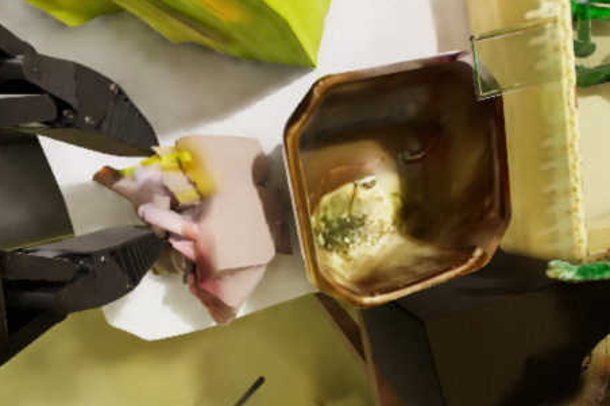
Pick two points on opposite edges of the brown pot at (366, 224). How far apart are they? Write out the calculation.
True span ≈ 11.9 cm
Edges: (381, 64), (422, 288)
Apparent span = √((422 - 381)² + (288 - 64)²) = 228 px
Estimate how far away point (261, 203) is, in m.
0.186
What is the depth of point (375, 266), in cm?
21.1
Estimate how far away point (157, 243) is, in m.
0.162
